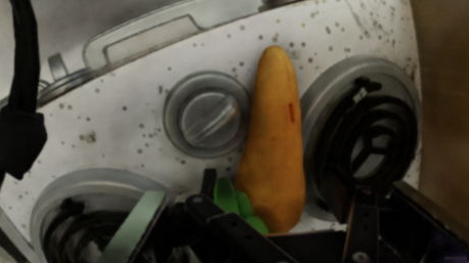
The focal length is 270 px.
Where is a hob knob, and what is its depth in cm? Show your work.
Location: (197, 117)
Edges: (182, 131), (237, 104)
Size in pixels = √((237 − 182)² + (131 − 104)²) = 61 px
Physical size ≈ 3.4 cm
Depth = focal length × physical size / size in pixels = 270 × 3.4 / 61 = 15.0 cm
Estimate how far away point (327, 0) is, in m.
0.142
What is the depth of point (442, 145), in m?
0.170
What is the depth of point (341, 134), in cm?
15.5
